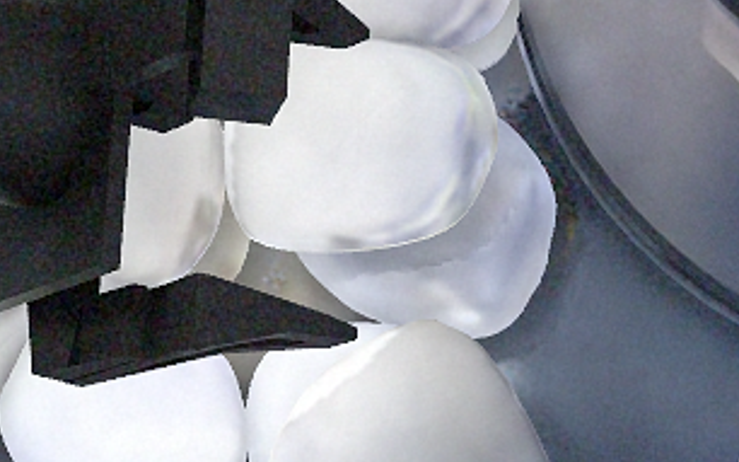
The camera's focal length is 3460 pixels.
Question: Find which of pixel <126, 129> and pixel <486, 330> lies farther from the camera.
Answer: I think pixel <486, 330>.

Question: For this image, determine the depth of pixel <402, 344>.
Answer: The camera is 1.25 meters from pixel <402, 344>.

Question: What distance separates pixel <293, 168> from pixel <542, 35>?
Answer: Looks like 0.11 meters.

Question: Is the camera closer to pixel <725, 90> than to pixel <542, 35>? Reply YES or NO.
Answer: YES

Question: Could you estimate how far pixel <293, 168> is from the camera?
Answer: Looks like 1.26 meters.

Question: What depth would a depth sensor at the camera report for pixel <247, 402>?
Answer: It's 1.29 meters away.

